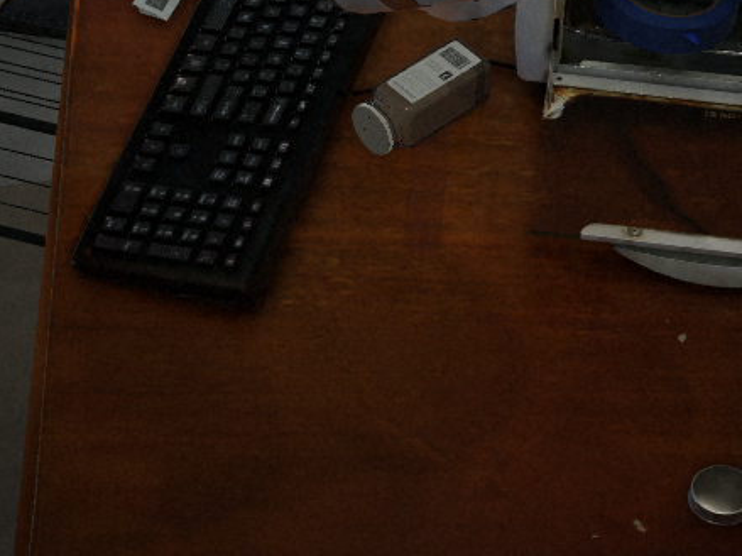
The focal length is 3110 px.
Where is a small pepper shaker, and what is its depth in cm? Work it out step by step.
Position in the image: (435, 81)
Endpoints: (360, 137), (485, 59)
Size in pixels = √((485 - 360)² + (137 - 59)²) = 147 px
Real size ≈ 11.1 cm
Distance = focal length × real size / size in pixels = 3110 × 11.1 / 147 = 234.8 cm
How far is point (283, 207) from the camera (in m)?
2.25
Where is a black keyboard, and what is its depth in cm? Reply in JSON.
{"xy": [181, 181], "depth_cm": 227.6}
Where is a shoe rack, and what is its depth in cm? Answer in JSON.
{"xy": [46, 127], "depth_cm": 297.8}
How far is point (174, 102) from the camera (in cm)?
233.8
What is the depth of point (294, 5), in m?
2.41
